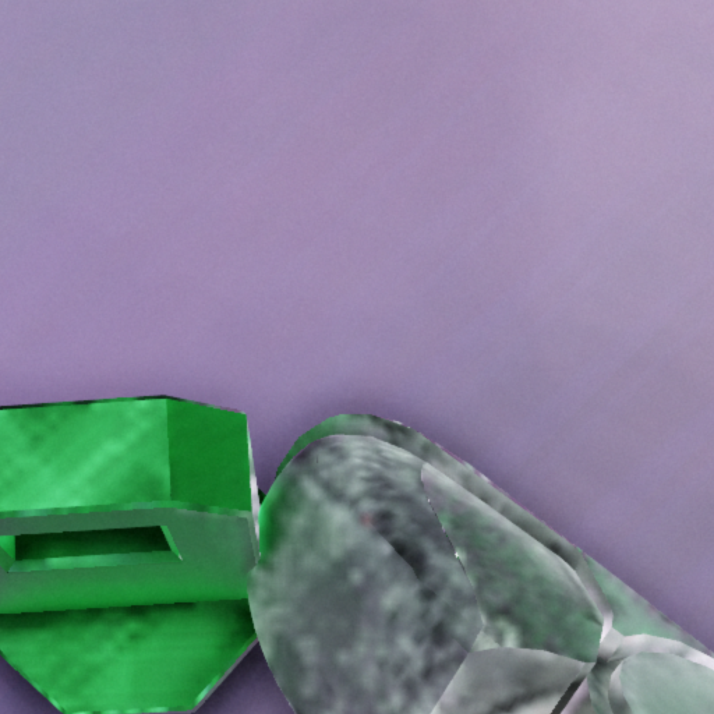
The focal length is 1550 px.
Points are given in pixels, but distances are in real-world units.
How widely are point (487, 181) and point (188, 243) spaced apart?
0.086ft

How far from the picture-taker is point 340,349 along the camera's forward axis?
13.1 cm

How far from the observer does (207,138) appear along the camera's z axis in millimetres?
137

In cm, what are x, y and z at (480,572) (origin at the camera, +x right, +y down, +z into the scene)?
(0.7, 1.2, 8.6)

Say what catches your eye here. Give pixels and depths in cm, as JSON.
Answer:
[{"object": "green bracket", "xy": [95, 617], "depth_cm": 10.7}]

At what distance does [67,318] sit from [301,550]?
4.8 cm

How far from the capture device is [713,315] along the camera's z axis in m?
0.133

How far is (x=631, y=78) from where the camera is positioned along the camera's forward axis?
140 millimetres

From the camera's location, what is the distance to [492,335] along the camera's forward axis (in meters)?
0.132

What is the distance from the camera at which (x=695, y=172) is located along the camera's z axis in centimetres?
13.7

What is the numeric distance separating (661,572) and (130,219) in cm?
5.4

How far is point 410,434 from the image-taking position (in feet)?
0.322

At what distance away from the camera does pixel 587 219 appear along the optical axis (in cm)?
13.6

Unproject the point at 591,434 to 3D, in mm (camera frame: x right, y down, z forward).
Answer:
(19, 6, 130)
